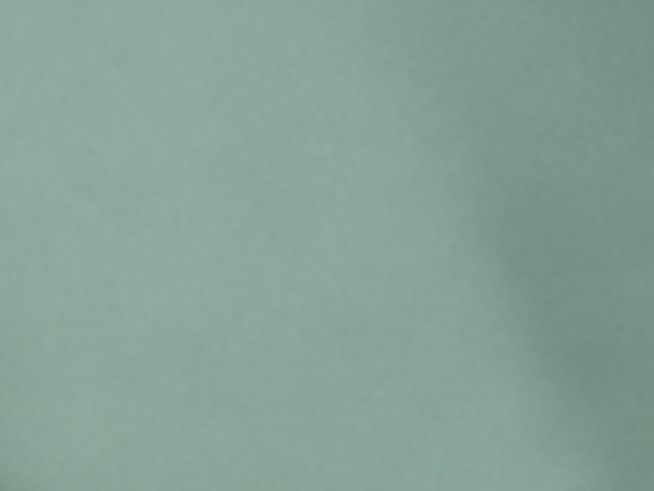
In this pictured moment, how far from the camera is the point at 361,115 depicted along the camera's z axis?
0.138 meters

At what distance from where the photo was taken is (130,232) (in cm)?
14.2

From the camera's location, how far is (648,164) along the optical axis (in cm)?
13.8

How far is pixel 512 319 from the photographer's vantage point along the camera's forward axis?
5.59 inches

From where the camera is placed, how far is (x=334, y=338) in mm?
143

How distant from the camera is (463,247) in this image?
14.1cm

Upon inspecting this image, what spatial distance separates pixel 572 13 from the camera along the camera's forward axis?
0.442 ft

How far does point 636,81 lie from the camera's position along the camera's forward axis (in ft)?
0.446

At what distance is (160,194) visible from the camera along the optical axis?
141mm
